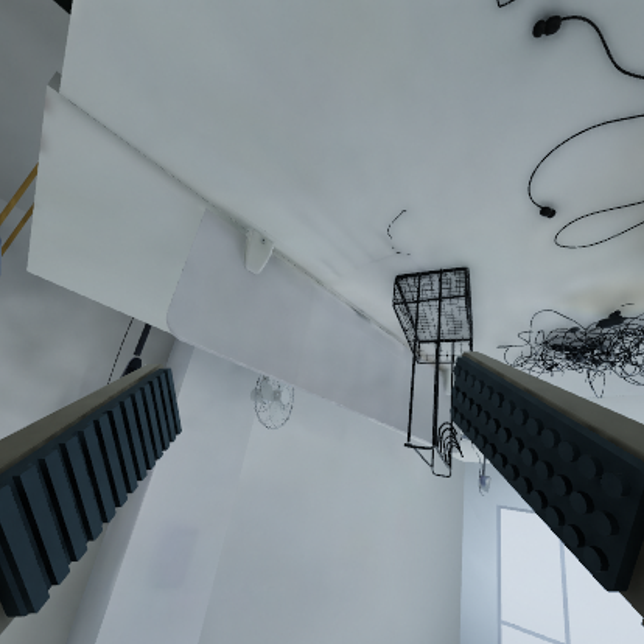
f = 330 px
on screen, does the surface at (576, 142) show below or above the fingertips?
The surface at (576, 142) appears above the fingertips in the photo.
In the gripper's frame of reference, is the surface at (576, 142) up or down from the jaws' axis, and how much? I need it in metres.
Move 0.153 metres up.
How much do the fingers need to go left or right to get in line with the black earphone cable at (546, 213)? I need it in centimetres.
Looks like 28.1 centimetres right.
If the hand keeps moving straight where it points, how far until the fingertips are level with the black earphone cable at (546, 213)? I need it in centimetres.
33.5 centimetres forward.
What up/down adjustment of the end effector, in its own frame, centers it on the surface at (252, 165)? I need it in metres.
Move 0.156 metres up.
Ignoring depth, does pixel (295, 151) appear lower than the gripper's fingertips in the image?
No.
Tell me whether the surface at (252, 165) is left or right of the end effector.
Confirmed: left.
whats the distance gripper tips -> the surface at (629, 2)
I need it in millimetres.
379 millimetres away.
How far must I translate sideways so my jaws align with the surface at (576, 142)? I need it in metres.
Roughly 0.264 metres right for the surface at (576, 142).
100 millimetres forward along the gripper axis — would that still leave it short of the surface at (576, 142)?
Yes.
